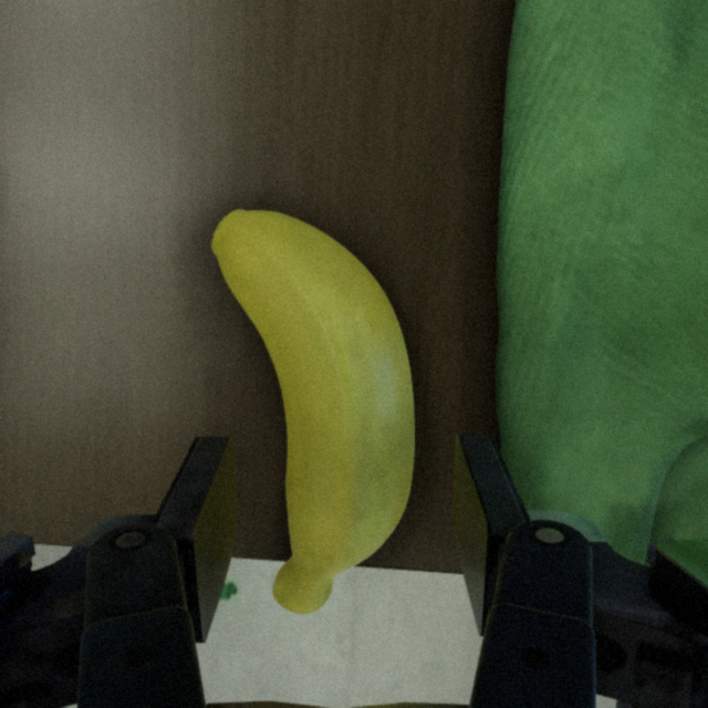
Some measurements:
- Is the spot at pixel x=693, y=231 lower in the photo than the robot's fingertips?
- no
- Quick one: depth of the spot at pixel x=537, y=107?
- 154 millimeters
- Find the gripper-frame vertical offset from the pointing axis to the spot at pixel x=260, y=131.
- up: 68 millimeters
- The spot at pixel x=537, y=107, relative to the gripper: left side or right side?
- right
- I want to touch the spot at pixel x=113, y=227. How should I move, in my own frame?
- left: 55 millimeters, up: 46 millimeters, forward: 36 millimeters
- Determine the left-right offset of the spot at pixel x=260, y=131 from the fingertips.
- left: 20 millimeters
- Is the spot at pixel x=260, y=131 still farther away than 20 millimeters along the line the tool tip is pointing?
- yes
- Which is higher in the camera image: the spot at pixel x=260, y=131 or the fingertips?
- the spot at pixel x=260, y=131
